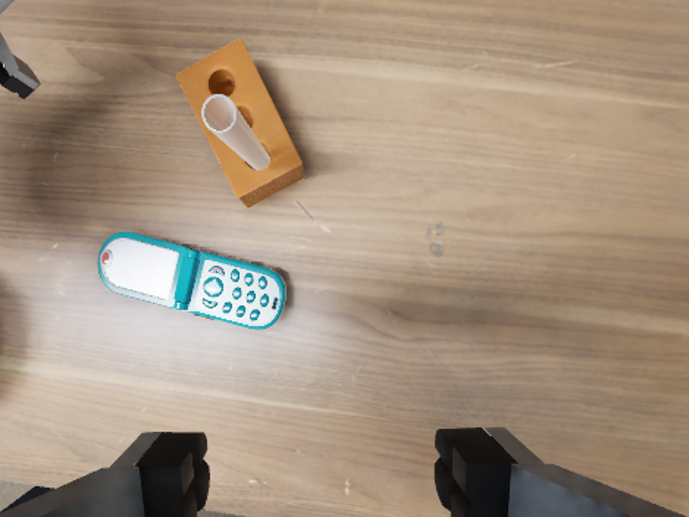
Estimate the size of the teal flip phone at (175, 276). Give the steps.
Physical span ~ 15.9 cm
Endpoints: (98, 256), (284, 305)
Apparent span = sqrt((284 - 98)**2 + (305 - 256)**2) = 192 px
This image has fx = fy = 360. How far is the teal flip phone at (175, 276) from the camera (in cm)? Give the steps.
Distance from the camera = focal length * physical span / apparent span = 360 * 15.9 / 192 = 29.8 cm
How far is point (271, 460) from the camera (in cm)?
32.6
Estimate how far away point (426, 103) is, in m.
0.29
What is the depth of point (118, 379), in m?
0.33
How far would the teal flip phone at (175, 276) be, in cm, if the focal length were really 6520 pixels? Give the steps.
Distance from the camera = focal length * physical span / apparent span = 6520 * 15.9 / 192 = 539.9 cm
